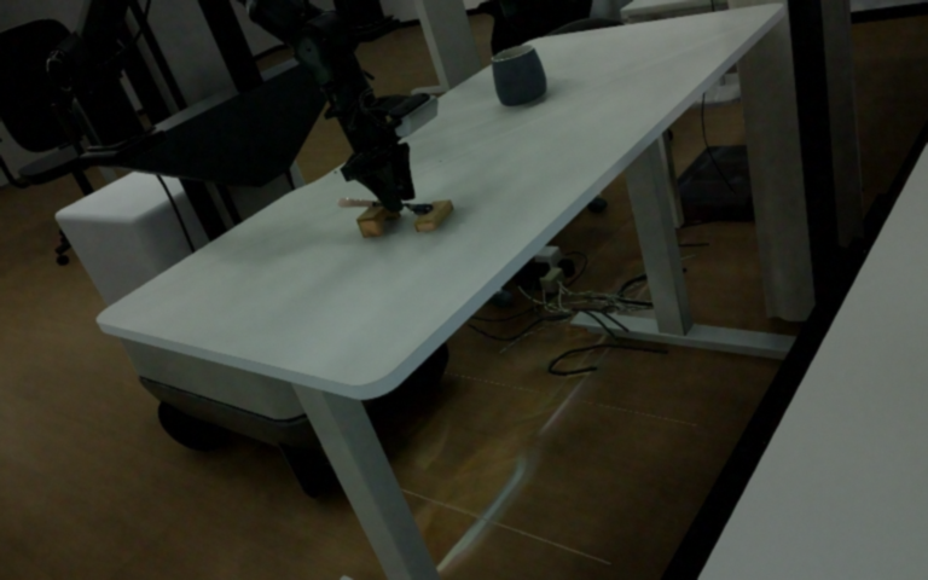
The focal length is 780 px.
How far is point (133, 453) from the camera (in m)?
2.23
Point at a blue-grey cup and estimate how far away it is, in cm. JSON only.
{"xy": [510, 73], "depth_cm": 136.6}
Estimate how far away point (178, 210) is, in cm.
162.9
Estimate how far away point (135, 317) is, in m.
1.08
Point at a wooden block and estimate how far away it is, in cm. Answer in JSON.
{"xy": [439, 214], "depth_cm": 103.6}
